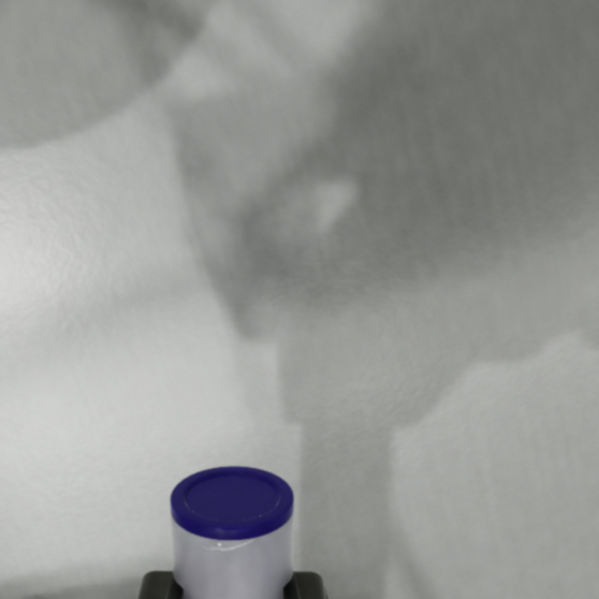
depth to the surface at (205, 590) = 14.2 centimeters.
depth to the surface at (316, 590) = 14.5 centimeters.
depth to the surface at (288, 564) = 14.6 centimeters.
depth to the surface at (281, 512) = 14.2 centimeters.
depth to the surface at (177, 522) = 14.2 centimeters.
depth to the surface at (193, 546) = 14.1 centimeters.
